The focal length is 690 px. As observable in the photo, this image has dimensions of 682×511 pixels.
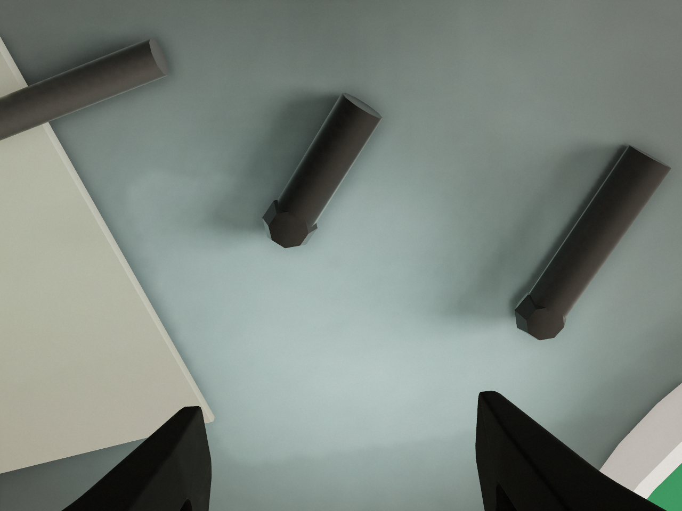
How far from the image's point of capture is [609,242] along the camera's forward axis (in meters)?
0.239

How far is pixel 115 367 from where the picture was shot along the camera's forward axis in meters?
0.283

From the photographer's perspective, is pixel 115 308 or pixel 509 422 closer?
pixel 509 422

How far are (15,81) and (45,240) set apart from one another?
2.33 inches

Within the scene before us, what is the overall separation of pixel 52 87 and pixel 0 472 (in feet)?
0.603

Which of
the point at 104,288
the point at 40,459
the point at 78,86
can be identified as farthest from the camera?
the point at 40,459

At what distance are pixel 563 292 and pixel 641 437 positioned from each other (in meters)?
0.086

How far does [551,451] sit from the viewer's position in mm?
86

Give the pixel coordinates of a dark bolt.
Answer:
[330,142]

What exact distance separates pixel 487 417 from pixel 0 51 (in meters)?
0.207

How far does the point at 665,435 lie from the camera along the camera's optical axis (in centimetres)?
27.4

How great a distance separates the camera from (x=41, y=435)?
30.0 cm

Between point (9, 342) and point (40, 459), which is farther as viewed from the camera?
point (40, 459)

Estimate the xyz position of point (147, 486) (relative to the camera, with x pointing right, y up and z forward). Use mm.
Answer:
(-23, -28, 83)

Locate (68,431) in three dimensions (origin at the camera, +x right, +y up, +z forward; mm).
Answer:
(-117, -76, 298)

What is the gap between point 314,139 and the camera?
0.235 m

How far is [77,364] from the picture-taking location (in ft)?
0.930

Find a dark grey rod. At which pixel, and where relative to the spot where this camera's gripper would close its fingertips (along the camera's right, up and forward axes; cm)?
[58, 99], offset (-9.2, 7.9, 11.0)

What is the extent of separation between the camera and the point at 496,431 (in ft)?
0.325
